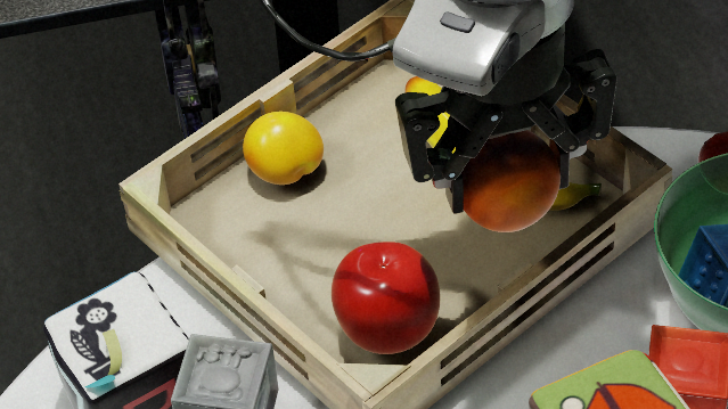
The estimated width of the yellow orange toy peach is 0.06 m.
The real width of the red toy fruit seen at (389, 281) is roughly 0.07 m.
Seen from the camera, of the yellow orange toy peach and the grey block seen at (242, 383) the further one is the yellow orange toy peach.
